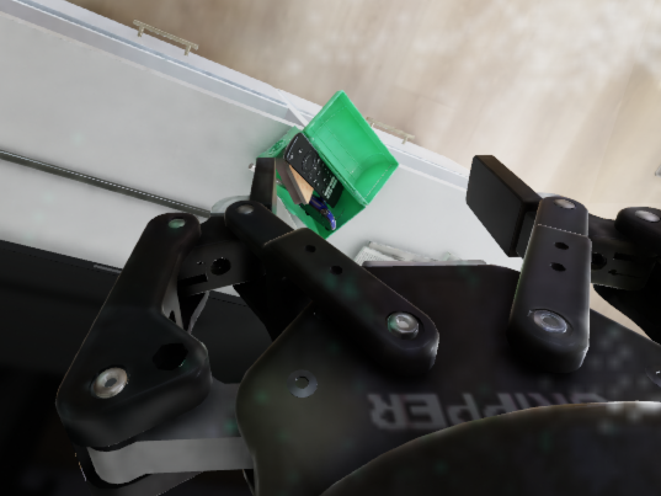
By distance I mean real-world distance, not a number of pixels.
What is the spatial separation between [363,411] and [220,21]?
1.105m

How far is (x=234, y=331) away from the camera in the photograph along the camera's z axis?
0.541m

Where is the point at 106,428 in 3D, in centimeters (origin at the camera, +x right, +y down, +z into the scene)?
(-3.6, 2.7, 6.7)

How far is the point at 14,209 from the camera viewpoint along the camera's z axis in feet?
1.606

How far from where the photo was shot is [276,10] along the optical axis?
3.150 ft

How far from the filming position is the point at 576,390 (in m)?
0.077

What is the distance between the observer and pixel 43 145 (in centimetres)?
45.9

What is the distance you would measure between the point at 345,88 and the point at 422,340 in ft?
3.772

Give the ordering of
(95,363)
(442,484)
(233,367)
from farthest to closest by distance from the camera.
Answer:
1. (233,367)
2. (95,363)
3. (442,484)

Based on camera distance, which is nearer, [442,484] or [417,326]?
[442,484]

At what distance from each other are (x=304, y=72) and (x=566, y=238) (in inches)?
42.91

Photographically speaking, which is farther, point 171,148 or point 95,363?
point 171,148

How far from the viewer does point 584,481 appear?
0.040m

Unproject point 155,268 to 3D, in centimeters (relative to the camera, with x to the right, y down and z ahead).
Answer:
(-4.1, 0.4, 9.1)

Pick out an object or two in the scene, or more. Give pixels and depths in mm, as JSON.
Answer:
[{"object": "black remote control", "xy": [297, 154], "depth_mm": 466}]

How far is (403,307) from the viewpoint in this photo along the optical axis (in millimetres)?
80

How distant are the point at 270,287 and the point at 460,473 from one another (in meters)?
0.067

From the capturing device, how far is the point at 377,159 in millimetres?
580
